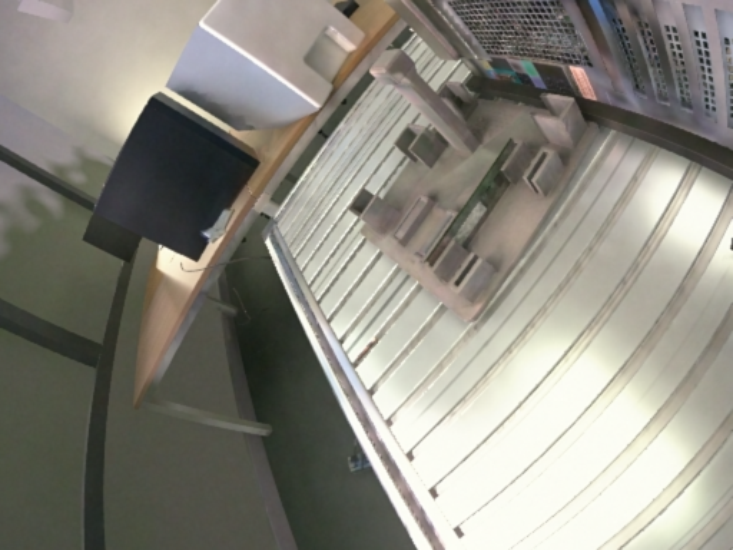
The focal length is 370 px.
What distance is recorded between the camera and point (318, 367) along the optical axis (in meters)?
1.694

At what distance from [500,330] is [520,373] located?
0.132 ft

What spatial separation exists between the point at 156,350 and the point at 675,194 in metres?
1.538

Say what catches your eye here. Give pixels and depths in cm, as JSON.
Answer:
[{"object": "green memory stick", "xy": [458, 228], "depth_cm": 30.8}, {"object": "large white box", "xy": [234, 66], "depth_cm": 85.0}, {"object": "dark tower", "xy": [181, 191], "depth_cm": 107.4}, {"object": "grey parts holder tray", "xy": [437, 199], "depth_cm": 37.5}]

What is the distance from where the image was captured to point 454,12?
287 mm

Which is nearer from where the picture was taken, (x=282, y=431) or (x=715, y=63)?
(x=715, y=63)

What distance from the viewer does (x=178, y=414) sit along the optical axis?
4.698 feet

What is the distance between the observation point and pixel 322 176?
608mm

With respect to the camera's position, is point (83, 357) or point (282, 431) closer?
point (83, 357)

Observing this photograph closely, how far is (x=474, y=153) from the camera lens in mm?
361

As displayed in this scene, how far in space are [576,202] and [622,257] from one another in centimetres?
7.1

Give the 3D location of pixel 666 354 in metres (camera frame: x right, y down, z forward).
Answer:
(0.192, 0.051, 0.177)

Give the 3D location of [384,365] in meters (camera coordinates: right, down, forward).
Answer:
(0.017, 0.088, 0.349)

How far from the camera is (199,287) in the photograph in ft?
3.797

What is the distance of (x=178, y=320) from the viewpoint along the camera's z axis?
118.5 cm

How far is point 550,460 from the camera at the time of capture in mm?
212

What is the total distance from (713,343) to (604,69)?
21.3 cm
